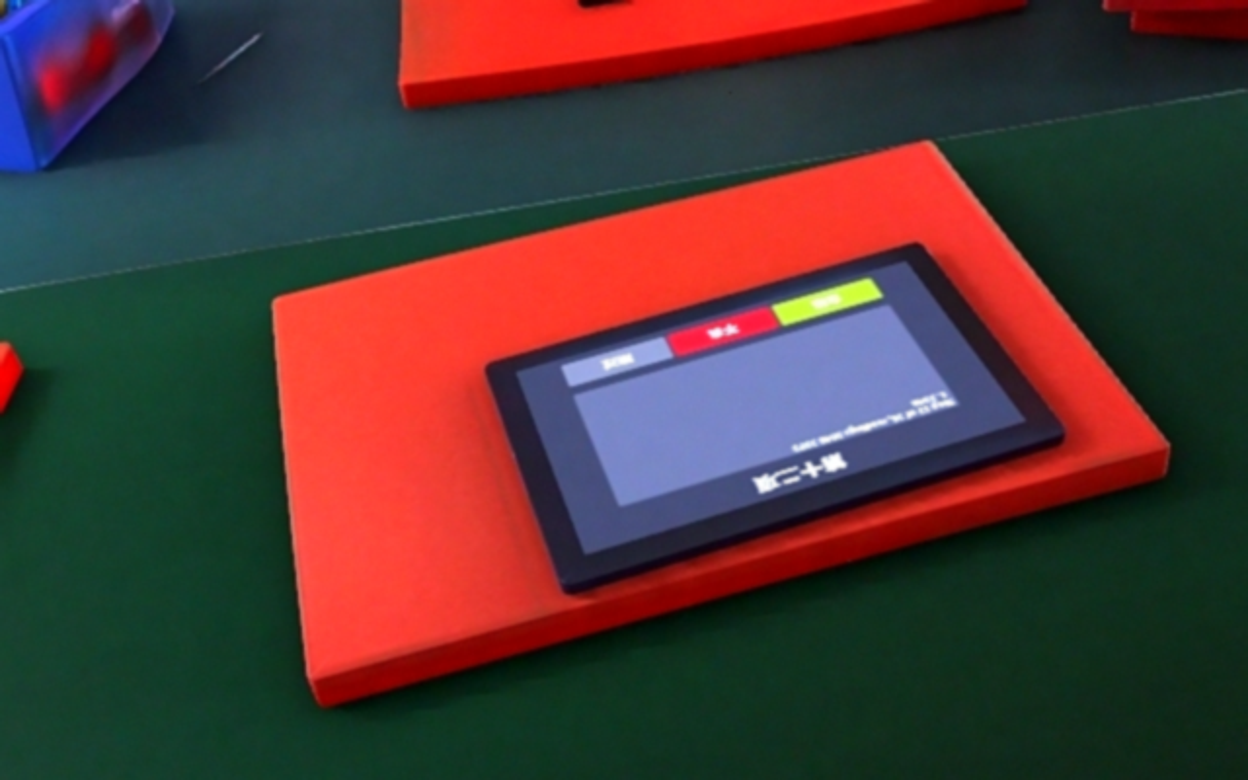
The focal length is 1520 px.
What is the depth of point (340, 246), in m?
0.940
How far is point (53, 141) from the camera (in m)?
1.055
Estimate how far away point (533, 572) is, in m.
0.694
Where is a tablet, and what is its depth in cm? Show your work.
Pixel: (792, 379)
Opposite edges: (522, 481), (994, 337)
Span in the image = sqrt((994 - 522)**2 + (481 - 337)**2) = 493 px
Real span ~ 24.6 cm
Distance = focal length * real span / span in the image = 1520 * 24.6 / 493 = 75.8 cm
